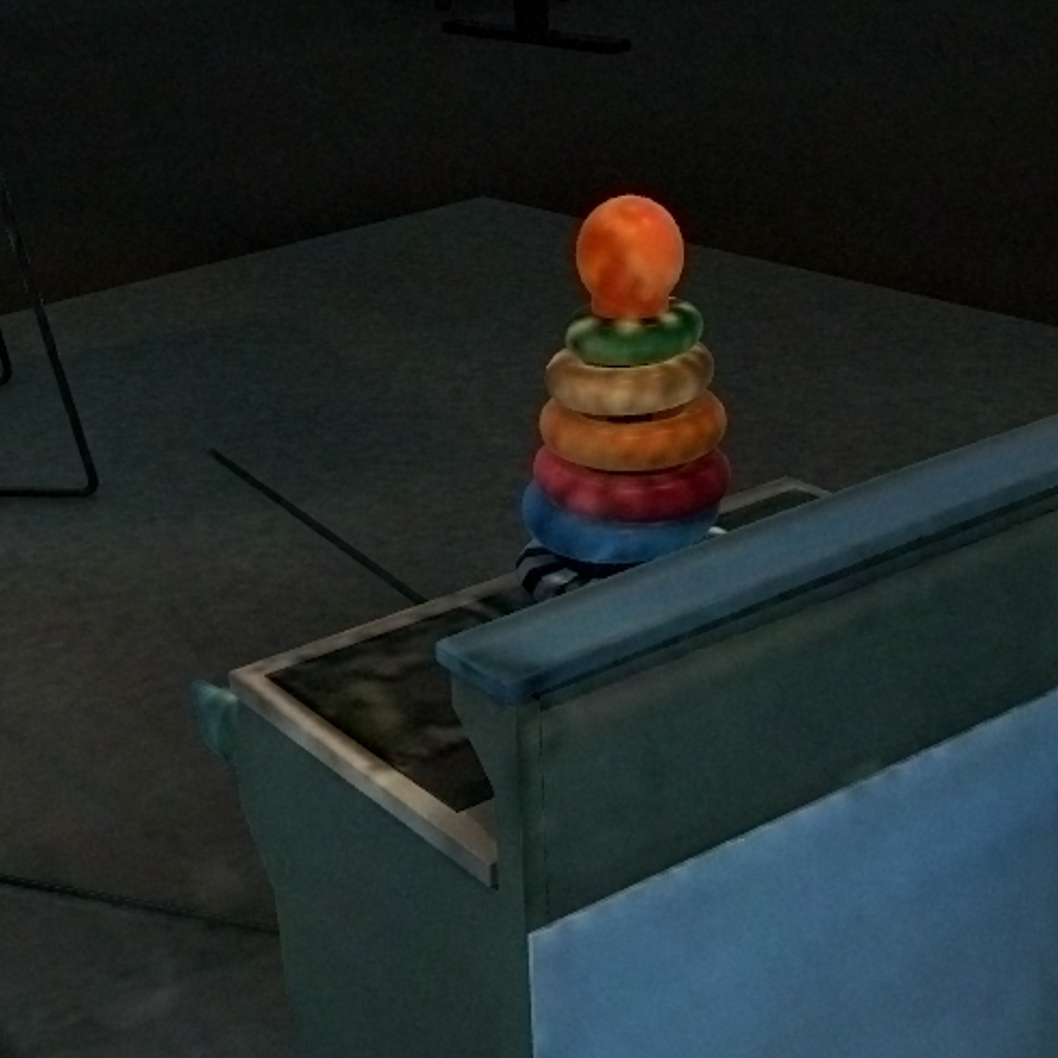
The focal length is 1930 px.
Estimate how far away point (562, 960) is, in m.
0.744
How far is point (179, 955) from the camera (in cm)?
134.8
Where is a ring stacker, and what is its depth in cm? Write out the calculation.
Position in the image: (626, 349)
Endpoints: (550, 394), (724, 412)
Size in pixels = sqrt((724 - 550)^2 + (412 - 394)^2) = 175 px
True size ≈ 8.1 cm
Depth = focal length * true size / size in pixels = 1930 * 8.1 / 175 = 89.3 cm
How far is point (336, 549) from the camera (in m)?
1.990
